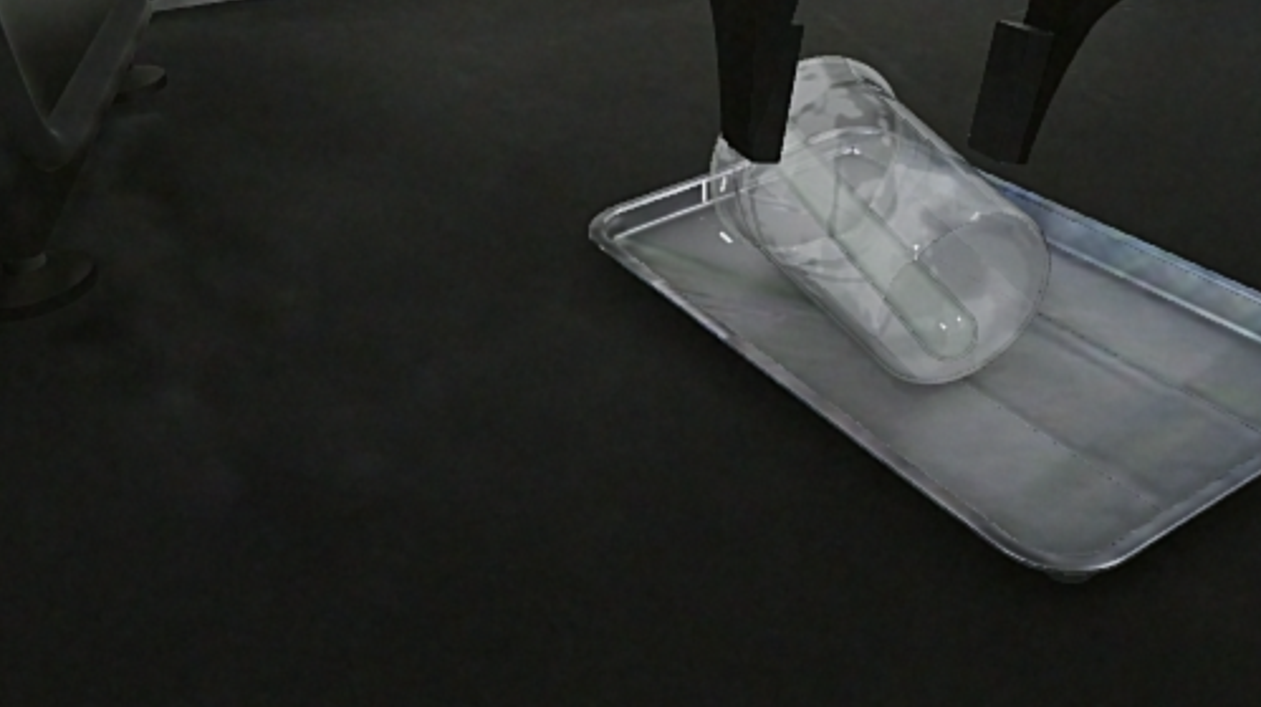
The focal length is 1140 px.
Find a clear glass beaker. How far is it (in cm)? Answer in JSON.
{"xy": [916, 256], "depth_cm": 32.4}
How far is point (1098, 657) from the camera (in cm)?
26.9
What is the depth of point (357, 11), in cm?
76.9
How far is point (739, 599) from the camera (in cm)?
29.3
